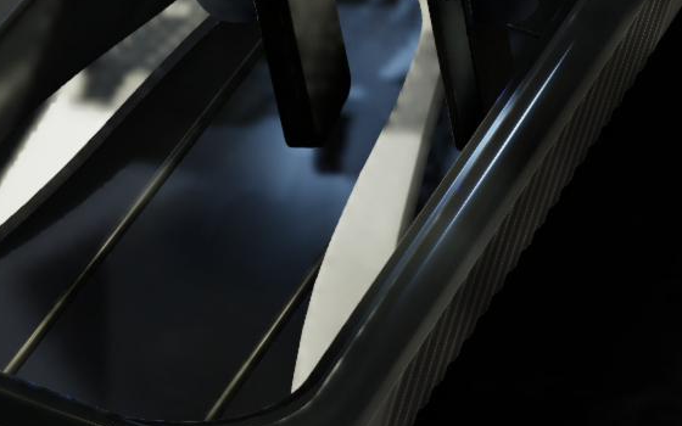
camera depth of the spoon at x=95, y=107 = 57 cm.
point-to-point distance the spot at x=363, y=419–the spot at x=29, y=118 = 15 cm.
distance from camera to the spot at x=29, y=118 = 57 cm.
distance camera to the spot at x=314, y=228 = 56 cm.
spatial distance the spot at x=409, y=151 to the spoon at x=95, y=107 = 6 cm.
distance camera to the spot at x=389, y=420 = 51 cm.
